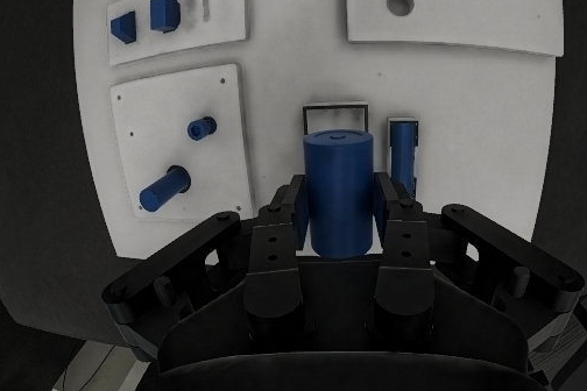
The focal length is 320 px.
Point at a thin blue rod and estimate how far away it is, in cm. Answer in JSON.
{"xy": [400, 154], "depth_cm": 19.7}
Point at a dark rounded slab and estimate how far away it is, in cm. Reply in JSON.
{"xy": [578, 374], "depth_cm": 73.1}
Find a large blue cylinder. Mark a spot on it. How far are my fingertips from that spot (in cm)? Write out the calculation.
Where the fingertips would meet: pixel (341, 196), depth ≈ 15.4 cm
Large blue cylinder: pixel (334, 182), depth ≈ 13.7 cm
Ahead = object depth - fingertip depth = 13.7 - 15.4 = -1.7 cm
Right of the fingertips ≈ -0.3 cm
Down from the fingertips ≈ -0.7 cm
Distance = √(ahead² + right² + down²) = √((-1.7)² + (-0.3)² + (-0.7)²) = 1.9 cm
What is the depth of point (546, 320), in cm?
6.3
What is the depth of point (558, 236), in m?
0.24
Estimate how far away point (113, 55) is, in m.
0.18
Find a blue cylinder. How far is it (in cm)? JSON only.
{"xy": [177, 180], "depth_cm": 20.0}
